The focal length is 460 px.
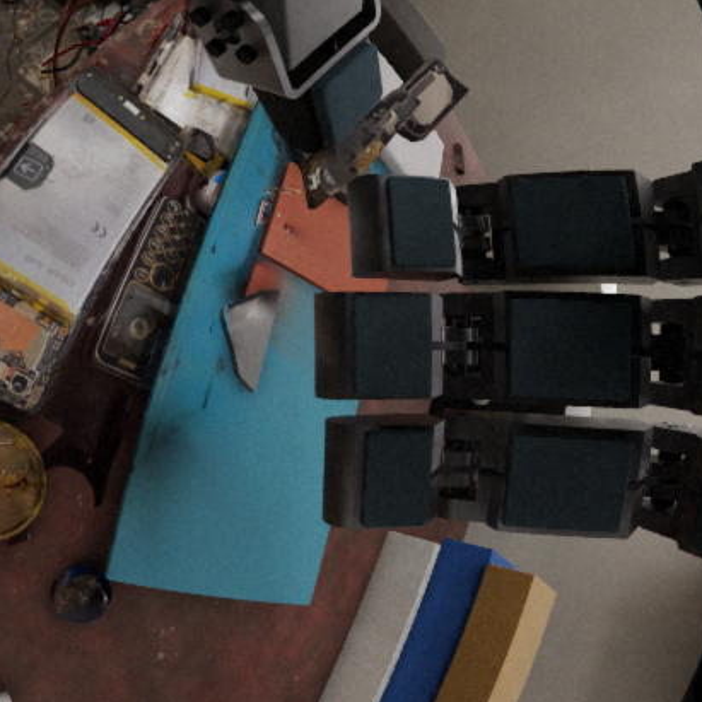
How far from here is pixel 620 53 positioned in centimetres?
83.6

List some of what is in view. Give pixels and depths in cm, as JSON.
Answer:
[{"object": "light blue slab", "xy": [226, 455], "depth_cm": 21.7}, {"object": "opened phone", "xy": [53, 241], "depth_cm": 17.0}, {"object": "blue box", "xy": [409, 675], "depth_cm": 31.8}]

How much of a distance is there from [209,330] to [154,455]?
66 millimetres

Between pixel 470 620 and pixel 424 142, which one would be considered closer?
pixel 470 620

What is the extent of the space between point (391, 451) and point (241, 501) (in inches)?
5.82

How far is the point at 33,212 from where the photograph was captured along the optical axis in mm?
161

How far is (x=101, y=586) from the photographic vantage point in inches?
7.21

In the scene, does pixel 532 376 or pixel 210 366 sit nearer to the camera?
pixel 532 376

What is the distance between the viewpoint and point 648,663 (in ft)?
1.551

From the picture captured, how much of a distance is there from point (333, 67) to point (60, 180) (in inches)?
5.97

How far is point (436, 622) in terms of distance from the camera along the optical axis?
0.336 m

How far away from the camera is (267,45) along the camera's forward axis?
6.8 cm

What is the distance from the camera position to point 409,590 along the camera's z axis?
0.356 m

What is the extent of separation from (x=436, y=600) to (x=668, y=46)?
4.035 ft

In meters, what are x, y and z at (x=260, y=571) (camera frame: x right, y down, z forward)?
(-0.046, 0.117, 0.223)

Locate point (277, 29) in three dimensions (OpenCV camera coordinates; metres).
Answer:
(-0.011, -0.057, 0.068)

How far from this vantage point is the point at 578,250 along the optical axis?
0.333 feet

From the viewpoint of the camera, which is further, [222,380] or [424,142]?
[424,142]
